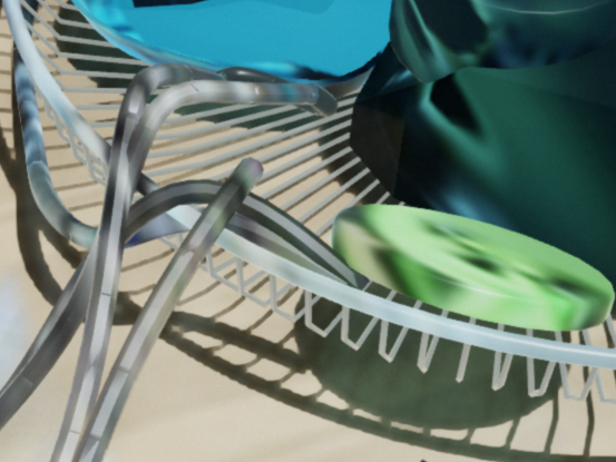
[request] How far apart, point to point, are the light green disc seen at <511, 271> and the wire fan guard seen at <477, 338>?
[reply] 3 cm
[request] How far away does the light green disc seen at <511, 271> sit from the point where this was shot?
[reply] 30 cm
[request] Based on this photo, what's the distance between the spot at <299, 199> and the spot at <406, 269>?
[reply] 8 cm
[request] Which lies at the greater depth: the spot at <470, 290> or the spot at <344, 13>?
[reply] the spot at <344, 13>
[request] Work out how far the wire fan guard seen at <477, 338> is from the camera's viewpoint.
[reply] 28 cm
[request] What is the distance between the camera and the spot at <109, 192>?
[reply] 29 cm
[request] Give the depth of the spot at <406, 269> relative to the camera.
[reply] 29 cm
